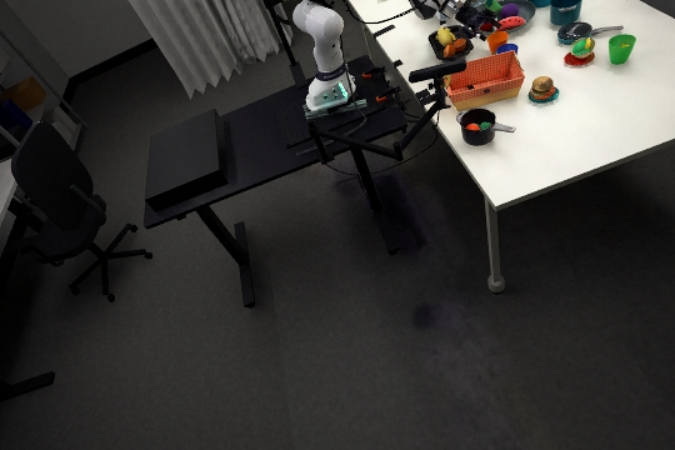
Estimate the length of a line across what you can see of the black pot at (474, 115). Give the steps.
Real span ≈ 12.5 cm
Opposite edges: (480, 108), (492, 141)
Apparent span = √((492 − 480)² + (141 − 108)²) = 35 px
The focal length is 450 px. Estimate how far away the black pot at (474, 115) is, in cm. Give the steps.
Depth = focal length × real span ÷ apparent span = 450 × 12.5 ÷ 35 = 160.7 cm
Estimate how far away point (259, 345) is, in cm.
236.5
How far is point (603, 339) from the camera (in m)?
1.797
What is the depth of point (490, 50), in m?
1.861
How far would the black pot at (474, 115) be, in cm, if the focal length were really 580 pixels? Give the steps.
Depth = focal length × real span ÷ apparent span = 580 × 12.5 ÷ 35 = 207.1 cm
